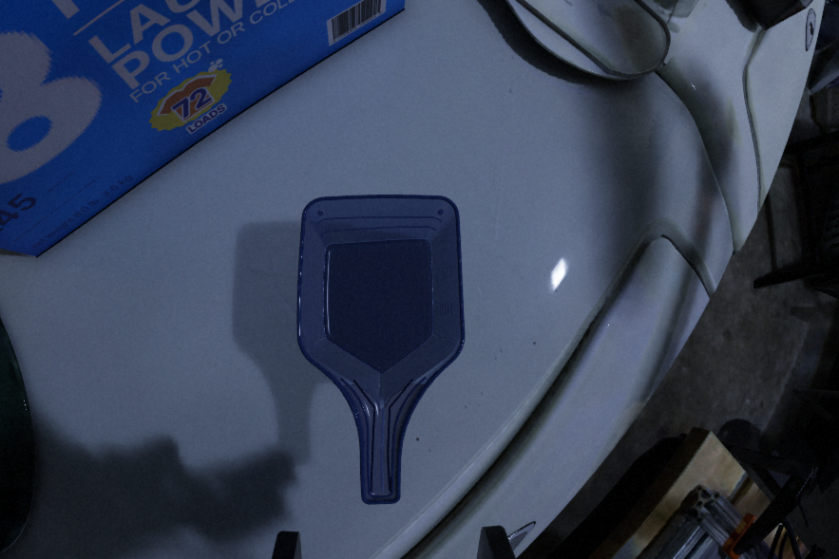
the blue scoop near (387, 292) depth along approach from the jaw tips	129 mm
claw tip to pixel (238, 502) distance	141 mm
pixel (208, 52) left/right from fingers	79 mm to the left
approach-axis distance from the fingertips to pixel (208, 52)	88 mm
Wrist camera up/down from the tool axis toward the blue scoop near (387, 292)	up
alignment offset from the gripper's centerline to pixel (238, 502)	78 mm to the left, 65 mm down
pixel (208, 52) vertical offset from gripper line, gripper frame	171 mm up
